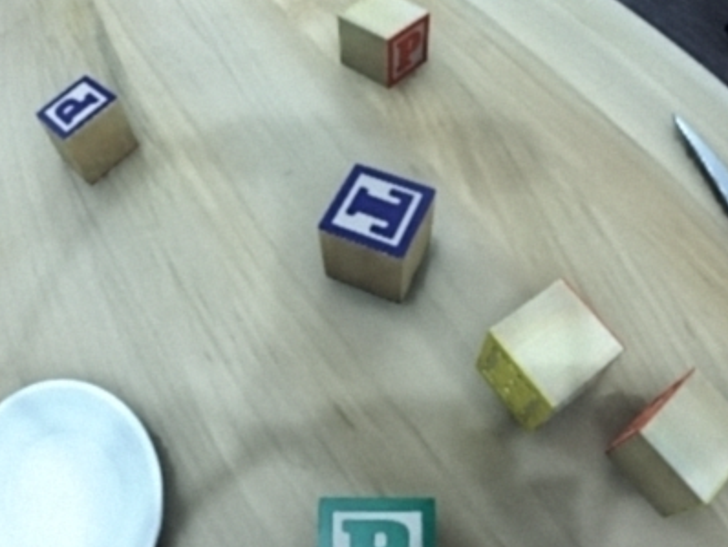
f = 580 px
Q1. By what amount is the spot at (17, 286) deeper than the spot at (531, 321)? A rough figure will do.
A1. 2 in.

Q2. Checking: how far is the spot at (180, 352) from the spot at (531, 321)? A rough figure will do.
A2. 5 in.

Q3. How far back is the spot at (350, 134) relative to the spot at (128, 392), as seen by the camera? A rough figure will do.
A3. 2 in.

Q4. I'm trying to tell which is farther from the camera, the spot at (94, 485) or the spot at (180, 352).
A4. The spot at (180, 352).

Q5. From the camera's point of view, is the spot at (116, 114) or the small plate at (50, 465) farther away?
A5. The spot at (116, 114).

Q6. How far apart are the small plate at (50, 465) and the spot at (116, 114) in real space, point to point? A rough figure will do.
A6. 6 in.

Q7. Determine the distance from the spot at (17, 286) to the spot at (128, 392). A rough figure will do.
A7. 3 in.

